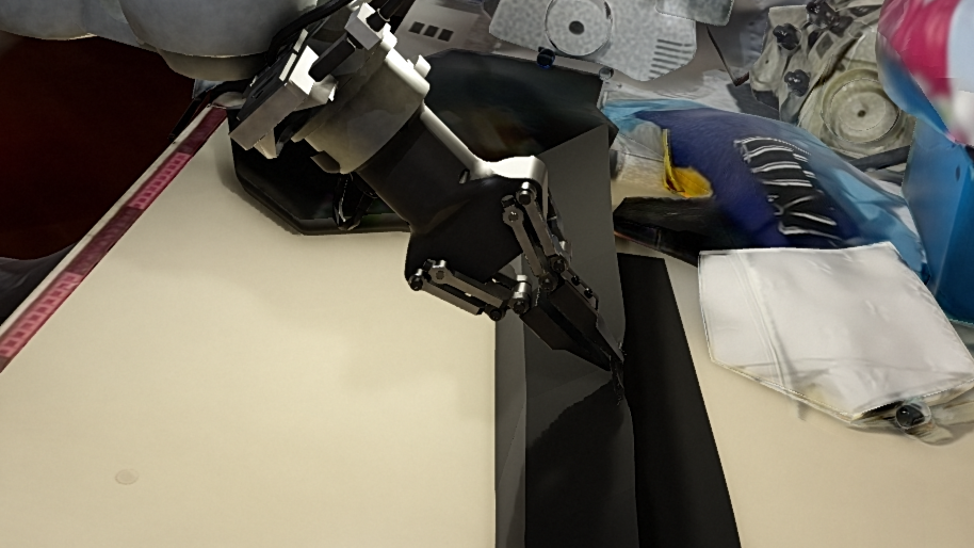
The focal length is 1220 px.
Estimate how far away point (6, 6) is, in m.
0.594
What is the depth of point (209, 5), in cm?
53.8
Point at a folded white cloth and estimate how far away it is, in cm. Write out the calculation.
Pixel: (848, 327)
Opposite edges: (706, 339), (953, 327)
Size in the image = √((953 - 706)² + (339 - 327)²) = 247 px
Real size ≈ 18.7 cm
Depth = focal length · real size / size in the image = 1220 · 18.7 / 247 = 92.4 cm
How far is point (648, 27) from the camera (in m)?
1.277
